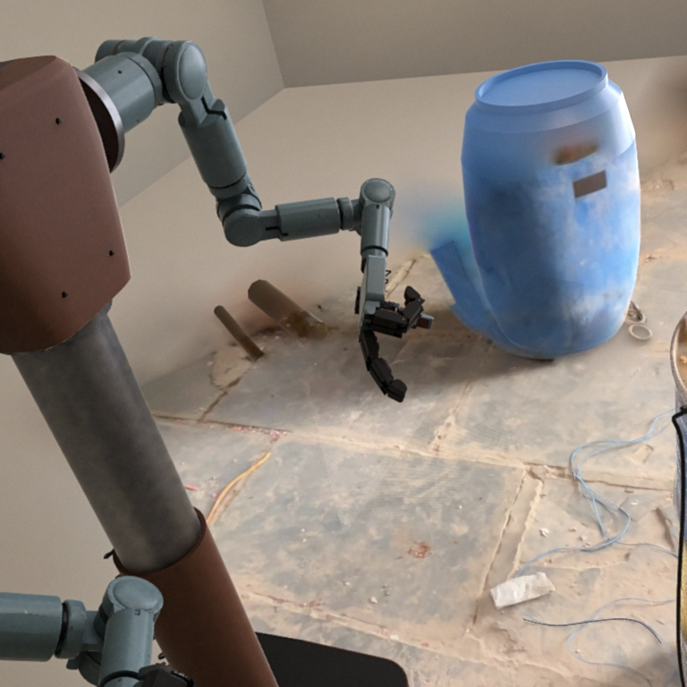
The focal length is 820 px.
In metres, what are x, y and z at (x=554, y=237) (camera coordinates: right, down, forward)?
(0.663, -0.334, 2.587)

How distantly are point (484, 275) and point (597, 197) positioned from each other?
49.3 cm

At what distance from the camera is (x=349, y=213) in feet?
4.754

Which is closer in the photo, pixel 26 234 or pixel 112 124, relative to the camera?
pixel 26 234

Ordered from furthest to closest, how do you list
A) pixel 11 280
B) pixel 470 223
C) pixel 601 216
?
pixel 470 223 → pixel 601 216 → pixel 11 280

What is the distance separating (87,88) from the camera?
1.064m

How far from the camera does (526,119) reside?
2.472m

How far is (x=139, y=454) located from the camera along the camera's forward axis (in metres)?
1.176

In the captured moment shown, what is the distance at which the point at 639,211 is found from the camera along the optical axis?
8.900 feet

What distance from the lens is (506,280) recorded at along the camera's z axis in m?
2.766

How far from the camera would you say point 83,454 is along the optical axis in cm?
114.5

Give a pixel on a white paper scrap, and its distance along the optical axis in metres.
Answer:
[507, 591], 2.118 metres

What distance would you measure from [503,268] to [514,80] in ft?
2.083

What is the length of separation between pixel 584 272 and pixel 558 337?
28.4 centimetres

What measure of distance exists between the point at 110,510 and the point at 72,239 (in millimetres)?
424

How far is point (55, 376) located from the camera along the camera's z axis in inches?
42.15

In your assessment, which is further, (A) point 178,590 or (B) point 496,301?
(B) point 496,301

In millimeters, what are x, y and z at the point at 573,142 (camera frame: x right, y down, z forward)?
(688, -600, 2454)

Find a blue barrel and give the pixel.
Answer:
(549, 301)
